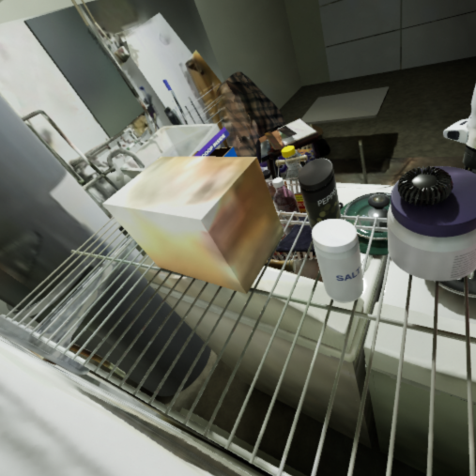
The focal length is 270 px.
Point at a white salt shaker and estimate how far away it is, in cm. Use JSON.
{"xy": [334, 236], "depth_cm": 25.4}
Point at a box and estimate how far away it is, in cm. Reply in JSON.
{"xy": [181, 204], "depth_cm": 29.6}
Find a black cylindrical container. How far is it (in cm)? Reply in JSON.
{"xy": [323, 207], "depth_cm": 35.8}
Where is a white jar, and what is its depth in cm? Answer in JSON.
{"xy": [453, 259], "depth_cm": 26.3}
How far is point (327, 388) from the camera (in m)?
0.794
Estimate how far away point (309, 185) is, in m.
0.339
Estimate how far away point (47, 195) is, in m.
0.890
